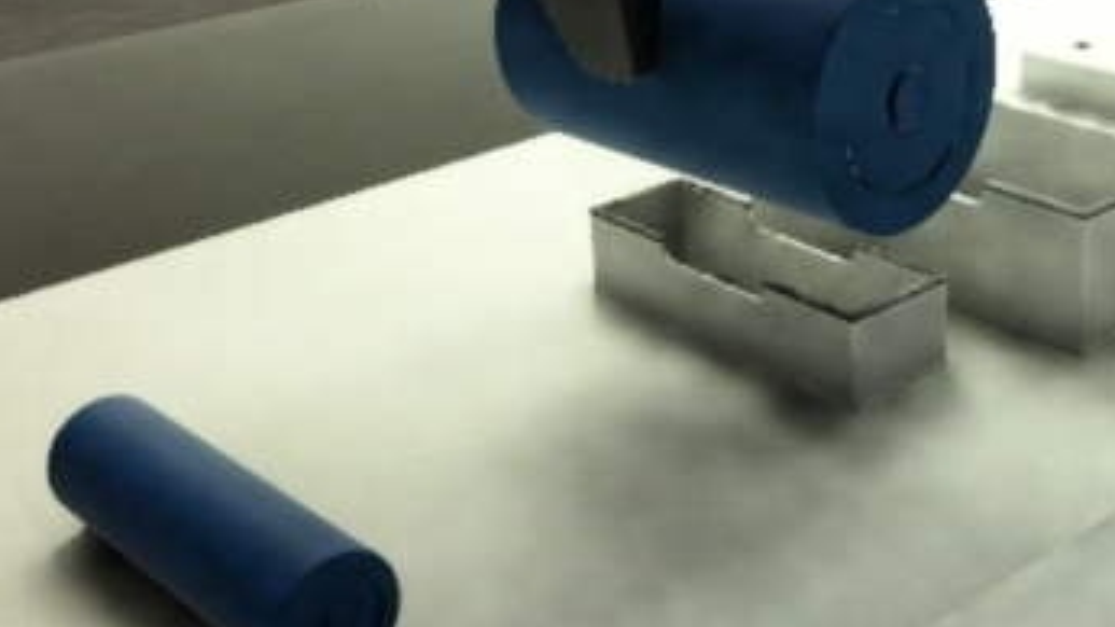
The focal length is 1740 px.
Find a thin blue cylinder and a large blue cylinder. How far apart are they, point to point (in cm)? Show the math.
Thin blue cylinder: pixel (292, 612), depth ≈ 16.7 cm
Large blue cylinder: pixel (900, 95), depth ≈ 19.8 cm
Difference in the image plane ≈ 8.0 cm
Depth difference = 19.8 - 16.7 = 3.1 cm
Total distance = sqrt(difference in the image plane^2 + depth difference^2) = sqrt(8.0^2 + 3.1^2) = 8.6 cm
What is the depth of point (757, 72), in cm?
19.5
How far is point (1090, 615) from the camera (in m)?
0.157
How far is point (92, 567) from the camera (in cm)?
19.6
